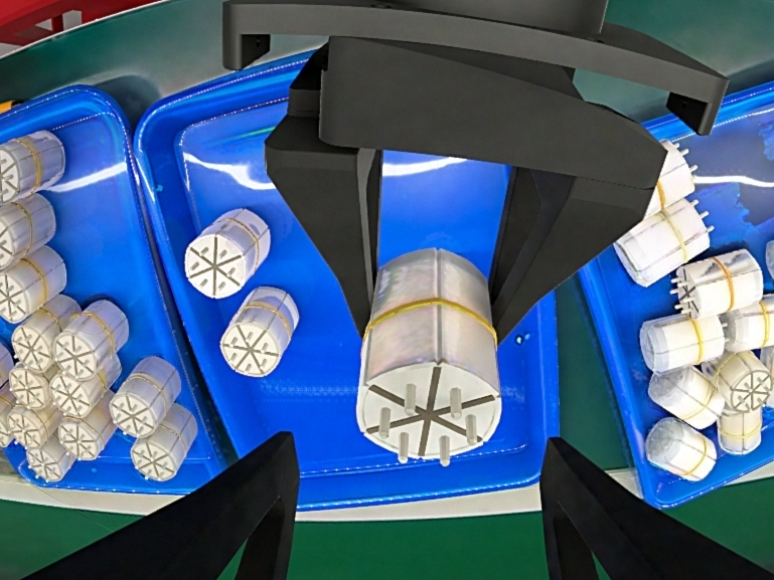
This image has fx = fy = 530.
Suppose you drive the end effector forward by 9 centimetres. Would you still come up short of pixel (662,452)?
yes
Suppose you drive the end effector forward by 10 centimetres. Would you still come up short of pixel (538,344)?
yes
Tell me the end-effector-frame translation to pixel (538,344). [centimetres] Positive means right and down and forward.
[7.4, 10.4, 22.7]
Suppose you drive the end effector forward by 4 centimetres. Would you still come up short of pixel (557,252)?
no
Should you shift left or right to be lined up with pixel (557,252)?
right
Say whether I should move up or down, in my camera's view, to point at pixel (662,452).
down
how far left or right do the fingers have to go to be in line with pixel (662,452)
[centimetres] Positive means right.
18.6
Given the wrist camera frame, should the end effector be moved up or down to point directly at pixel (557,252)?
up
